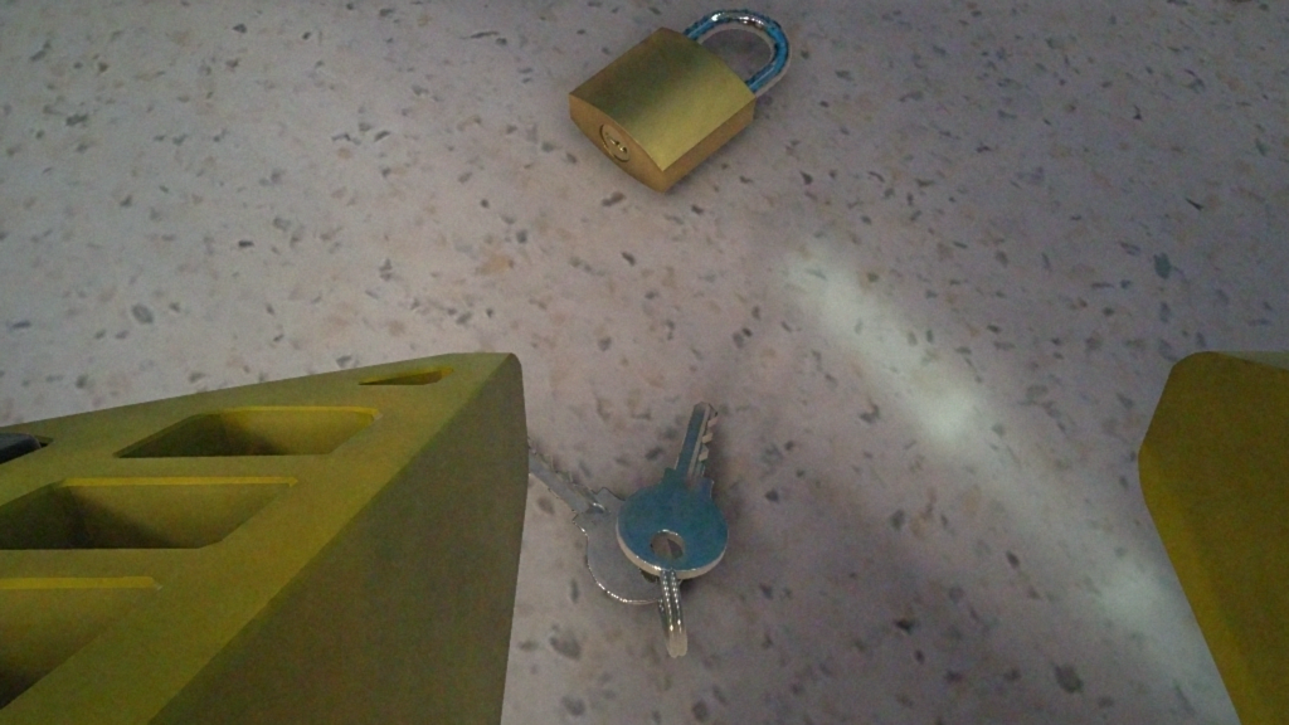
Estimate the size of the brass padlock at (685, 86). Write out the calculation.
Real span ≈ 4.3 cm
Edge pixels: (603, 153), (771, 18)
Apparent span = √((771 - 603)² + (153 - 18)²) = 216 px
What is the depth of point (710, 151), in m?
0.15
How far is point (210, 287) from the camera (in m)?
0.14
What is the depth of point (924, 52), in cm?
16.8
